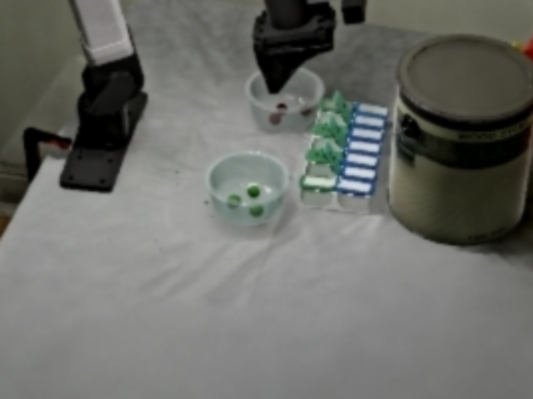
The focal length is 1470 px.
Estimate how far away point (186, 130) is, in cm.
193.2
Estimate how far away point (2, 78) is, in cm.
272.5
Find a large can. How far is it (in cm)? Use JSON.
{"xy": [440, 180], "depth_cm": 171.6}
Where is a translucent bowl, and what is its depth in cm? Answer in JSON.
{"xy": [238, 178], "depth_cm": 183.9}
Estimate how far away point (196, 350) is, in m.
1.62
